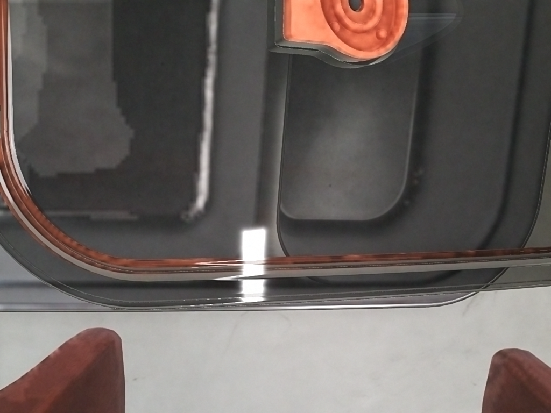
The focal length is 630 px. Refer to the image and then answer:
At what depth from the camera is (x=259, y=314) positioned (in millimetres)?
253

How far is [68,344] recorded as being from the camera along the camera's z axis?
108mm

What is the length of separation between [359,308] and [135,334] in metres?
0.096

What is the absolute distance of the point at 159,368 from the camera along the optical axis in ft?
0.807

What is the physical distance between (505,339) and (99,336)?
8.76 inches

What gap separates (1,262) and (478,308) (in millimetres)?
197

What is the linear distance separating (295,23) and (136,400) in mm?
164

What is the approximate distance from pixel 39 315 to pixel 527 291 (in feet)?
0.681

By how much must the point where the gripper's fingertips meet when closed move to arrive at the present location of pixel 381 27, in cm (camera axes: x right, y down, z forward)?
(2.3, -8.2, 4.7)

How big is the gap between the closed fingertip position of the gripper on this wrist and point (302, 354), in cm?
14.1

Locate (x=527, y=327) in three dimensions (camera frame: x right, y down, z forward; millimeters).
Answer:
(115, 55, 287)

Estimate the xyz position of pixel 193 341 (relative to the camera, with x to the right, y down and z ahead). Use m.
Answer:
(-0.032, 0.053, 0.248)

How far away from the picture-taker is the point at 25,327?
0.756 ft

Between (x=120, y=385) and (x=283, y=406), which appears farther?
(x=283, y=406)

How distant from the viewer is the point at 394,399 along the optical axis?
27.5cm

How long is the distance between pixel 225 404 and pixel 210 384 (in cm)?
1.1

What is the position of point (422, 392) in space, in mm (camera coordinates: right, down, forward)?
(65, 82, 278)

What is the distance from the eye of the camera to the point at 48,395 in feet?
0.298

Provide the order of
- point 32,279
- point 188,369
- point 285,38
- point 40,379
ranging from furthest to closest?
point 188,369 > point 32,279 > point 285,38 > point 40,379

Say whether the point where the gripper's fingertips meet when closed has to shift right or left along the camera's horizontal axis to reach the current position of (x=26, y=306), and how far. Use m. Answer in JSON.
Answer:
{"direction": "left", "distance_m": 0.071}

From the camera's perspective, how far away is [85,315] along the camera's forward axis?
23.5 cm

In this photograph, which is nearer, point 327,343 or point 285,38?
point 285,38

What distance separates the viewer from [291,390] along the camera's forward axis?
0.860ft

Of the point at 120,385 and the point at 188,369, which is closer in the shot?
the point at 120,385

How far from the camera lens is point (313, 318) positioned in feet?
0.850

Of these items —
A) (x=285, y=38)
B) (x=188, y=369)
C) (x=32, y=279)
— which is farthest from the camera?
(x=188, y=369)

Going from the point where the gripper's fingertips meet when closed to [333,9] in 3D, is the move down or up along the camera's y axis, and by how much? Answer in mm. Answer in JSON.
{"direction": "up", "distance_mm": 84}
